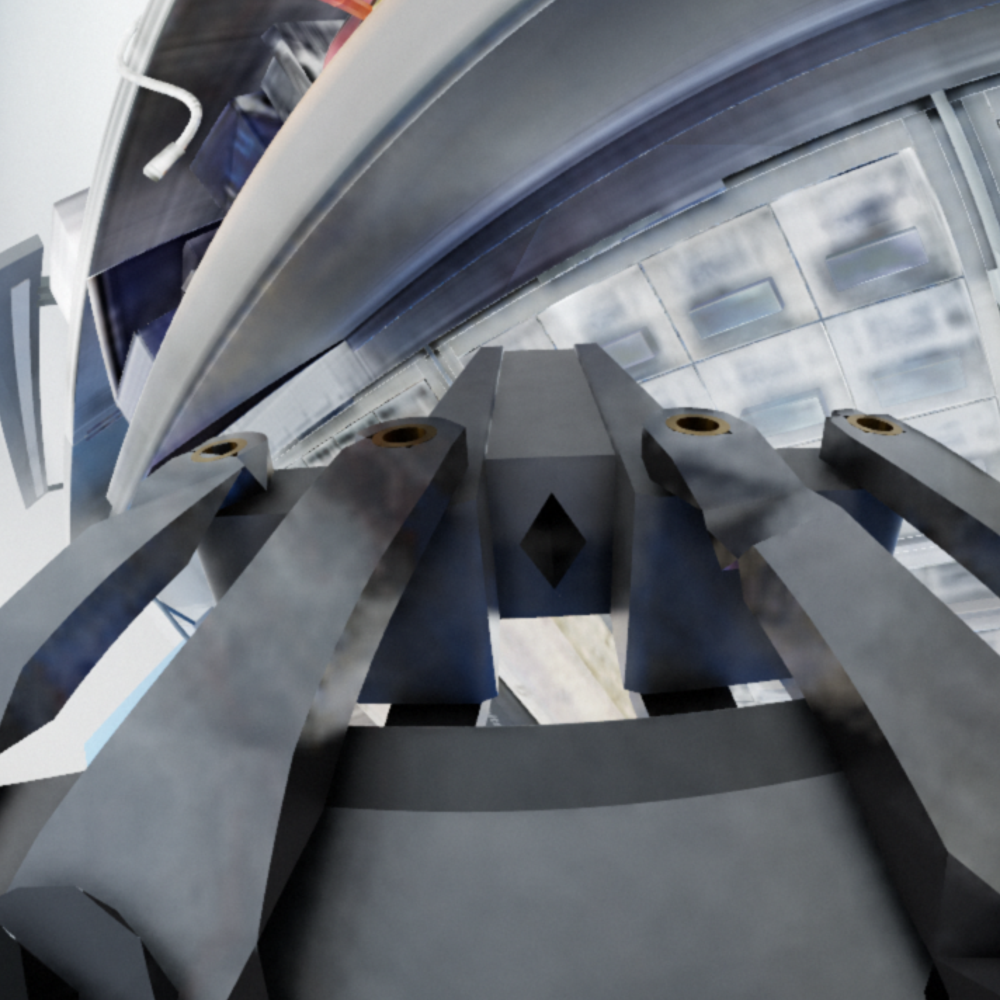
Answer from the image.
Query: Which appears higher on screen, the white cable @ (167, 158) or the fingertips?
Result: the white cable @ (167, 158)
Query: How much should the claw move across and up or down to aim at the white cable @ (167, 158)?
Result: left 18 cm / up 9 cm
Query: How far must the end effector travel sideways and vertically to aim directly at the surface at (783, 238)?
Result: right 10 cm / up 4 cm
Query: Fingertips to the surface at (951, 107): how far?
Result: about 18 cm
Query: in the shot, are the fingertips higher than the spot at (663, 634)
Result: yes
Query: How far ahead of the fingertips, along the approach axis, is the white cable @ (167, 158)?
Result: about 16 cm
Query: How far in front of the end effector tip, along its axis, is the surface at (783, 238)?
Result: about 11 cm
